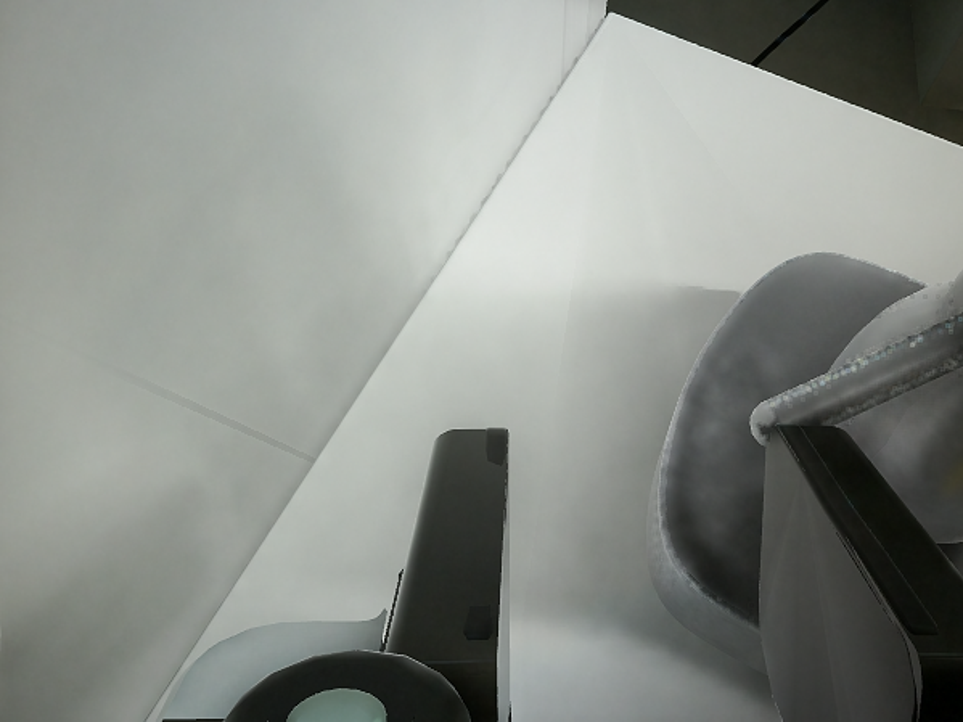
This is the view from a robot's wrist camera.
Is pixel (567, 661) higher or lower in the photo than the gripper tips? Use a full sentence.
Pixel (567, 661) is lower in the photo.
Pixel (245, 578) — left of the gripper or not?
Yes
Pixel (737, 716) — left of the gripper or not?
No
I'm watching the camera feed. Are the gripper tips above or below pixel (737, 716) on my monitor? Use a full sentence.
In the image, the gripper tips are above pixel (737, 716).
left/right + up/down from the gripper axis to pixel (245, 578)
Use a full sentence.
In the end effector's frame, pointing the fingers straight at pixel (245, 578) calls for a shift of 4.8cm to the left and 2.9cm down.
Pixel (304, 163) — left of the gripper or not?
Yes
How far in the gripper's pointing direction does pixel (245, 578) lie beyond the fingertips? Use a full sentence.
Along where the gripper points, the separation between its tips and pixel (245, 578) is 4.1cm.
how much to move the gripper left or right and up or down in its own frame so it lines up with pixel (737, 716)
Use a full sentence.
The sideways and vertical offset from the gripper's axis to pixel (737, 716) is 1.8cm to the right and 4.2cm down.
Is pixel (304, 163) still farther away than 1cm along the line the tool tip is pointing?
Yes
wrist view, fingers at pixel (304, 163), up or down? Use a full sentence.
In the gripper's camera frame, the direction toward pixel (304, 163) is up.
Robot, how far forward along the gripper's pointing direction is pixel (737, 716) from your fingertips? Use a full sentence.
In the gripper's forward direction, the gap from the tips to pixel (737, 716) measures 2.9cm.
